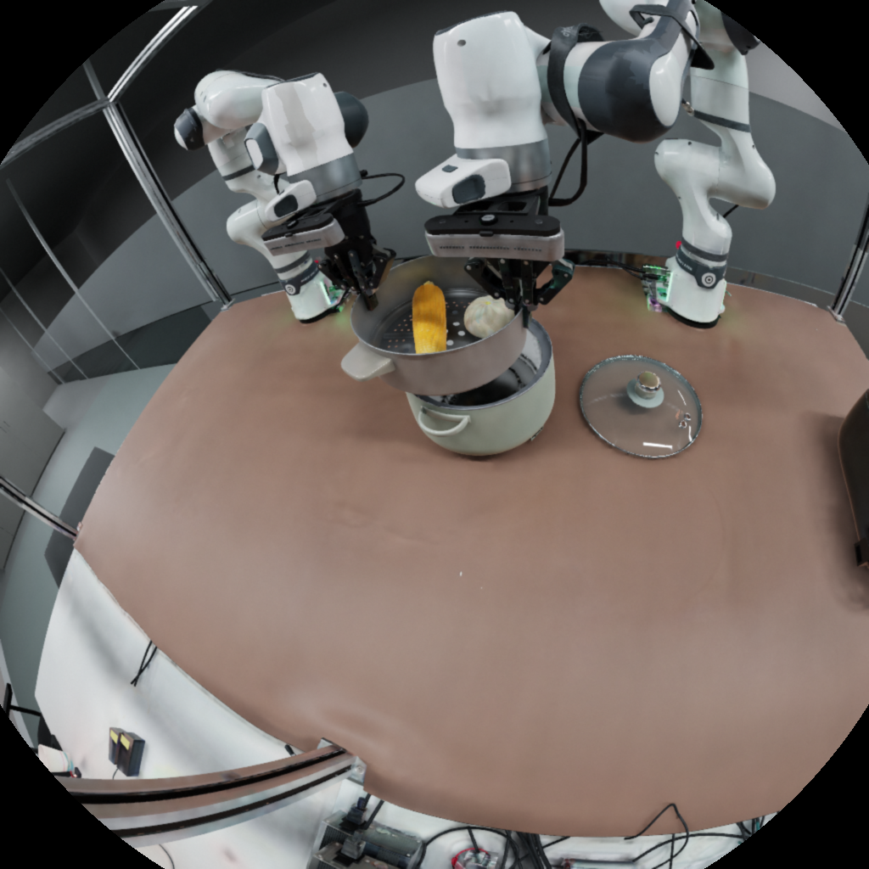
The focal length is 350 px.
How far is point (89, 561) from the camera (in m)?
0.659
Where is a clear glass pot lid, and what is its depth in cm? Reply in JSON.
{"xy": [619, 385], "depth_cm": 55.4}
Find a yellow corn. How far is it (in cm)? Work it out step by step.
Location: (432, 318)
Edge pixels: (412, 317), (445, 317)
Apparent size = 445 - 412 = 33 px
Physical size ≈ 4.7 cm
Distance = focal length · physical size / apparent size = 350 · 4.7 / 33 = 49.8 cm
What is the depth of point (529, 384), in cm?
48.0
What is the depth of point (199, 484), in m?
0.708
